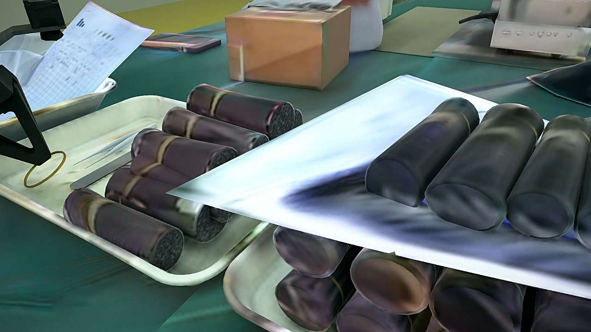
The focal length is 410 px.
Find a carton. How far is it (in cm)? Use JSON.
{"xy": [262, 41], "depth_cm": 62.2}
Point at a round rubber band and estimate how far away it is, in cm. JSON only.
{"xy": [25, 184], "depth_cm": 37.1}
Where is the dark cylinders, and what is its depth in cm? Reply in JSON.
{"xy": [485, 184], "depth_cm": 18.7}
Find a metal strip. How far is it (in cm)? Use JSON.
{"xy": [99, 174], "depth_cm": 41.0}
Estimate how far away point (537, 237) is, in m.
0.18
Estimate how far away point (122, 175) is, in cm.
33.4
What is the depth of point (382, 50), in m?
0.82
